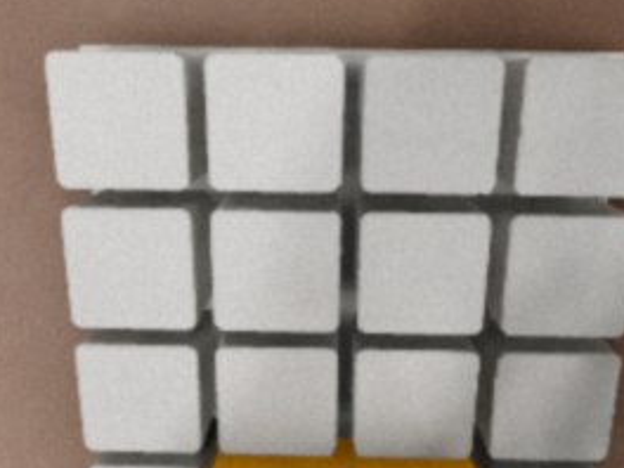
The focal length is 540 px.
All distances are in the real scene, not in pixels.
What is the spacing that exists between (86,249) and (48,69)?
0.124 ft

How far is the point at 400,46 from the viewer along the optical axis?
0.422ft

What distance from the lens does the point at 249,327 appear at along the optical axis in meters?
0.12

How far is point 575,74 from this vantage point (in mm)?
104

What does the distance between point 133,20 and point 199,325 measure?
0.247ft

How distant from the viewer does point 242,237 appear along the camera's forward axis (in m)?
0.12

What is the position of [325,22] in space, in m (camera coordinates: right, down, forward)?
(0.003, -0.051, 0.128)

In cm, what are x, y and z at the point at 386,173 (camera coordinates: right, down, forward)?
(1.5, -1.3, 11.2)

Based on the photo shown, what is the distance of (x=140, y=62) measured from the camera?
10.7 cm

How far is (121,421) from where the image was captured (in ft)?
0.43

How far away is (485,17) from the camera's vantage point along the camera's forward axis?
12.6 cm

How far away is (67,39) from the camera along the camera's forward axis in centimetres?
13.1

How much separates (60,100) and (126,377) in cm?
6.3

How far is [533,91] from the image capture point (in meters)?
0.11

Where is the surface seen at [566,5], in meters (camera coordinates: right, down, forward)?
(0.060, -0.054, 0.124)
